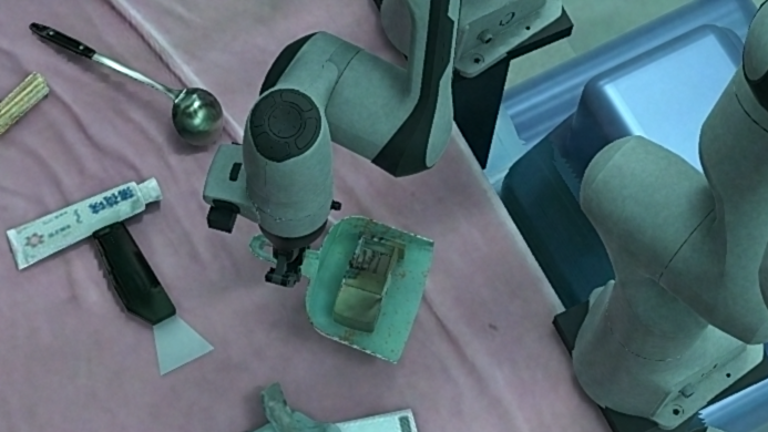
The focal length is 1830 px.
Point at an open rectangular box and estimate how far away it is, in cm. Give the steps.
Position in the image: (376, 273)
Opposite edges: (352, 328), (384, 238)
Apparent size = sqrt((384 - 352)**2 + (328 - 238)**2) = 96 px
Physical size ~ 11.0 cm
Depth = focal length * physical size / apparent size = 1830 * 11.0 / 96 = 209.7 cm
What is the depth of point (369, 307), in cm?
203.9
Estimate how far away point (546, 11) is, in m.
2.254
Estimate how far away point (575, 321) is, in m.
2.129
